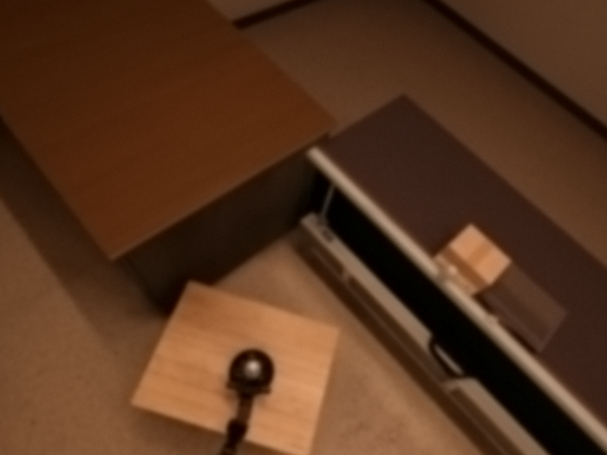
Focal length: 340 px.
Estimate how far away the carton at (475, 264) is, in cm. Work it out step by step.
Real size: about 23.1 cm
Edges: (451, 241), (493, 281)
Size in pixels = sqrt((493 - 451)^2 + (281 - 241)^2) = 58 px
Depth = focal length * real size / size in pixels = 340 * 23.1 / 58 = 135.4 cm
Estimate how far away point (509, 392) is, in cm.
170.8
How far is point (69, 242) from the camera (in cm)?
217.4
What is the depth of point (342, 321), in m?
2.262
